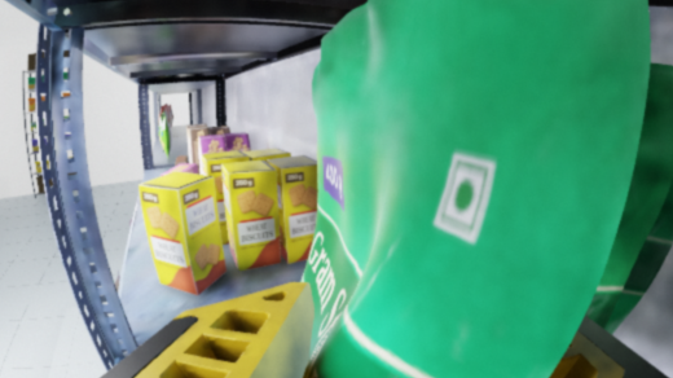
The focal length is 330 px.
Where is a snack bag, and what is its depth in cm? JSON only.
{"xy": [498, 170], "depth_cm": 3.5}
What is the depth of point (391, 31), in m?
0.075
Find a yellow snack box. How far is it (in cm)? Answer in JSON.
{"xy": [192, 209], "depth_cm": 41.0}
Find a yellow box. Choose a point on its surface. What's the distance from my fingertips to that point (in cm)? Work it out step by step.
Where the fingertips would meet: pixel (377, 296), depth ≈ 9.1 cm
Yellow box: pixel (253, 250), depth ≈ 50.3 cm
Ahead = object depth − fingertip depth = 50.3 − 9.1 = 41.2 cm
Right of the fingertips ≈ -17.9 cm
Down from the fingertips ≈ 9.8 cm
Distance = √(ahead² + right² + down²) = √(41.2² + (-17.9)² + 9.8²) = 46.0 cm
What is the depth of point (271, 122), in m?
0.919
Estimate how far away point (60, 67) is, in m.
0.201
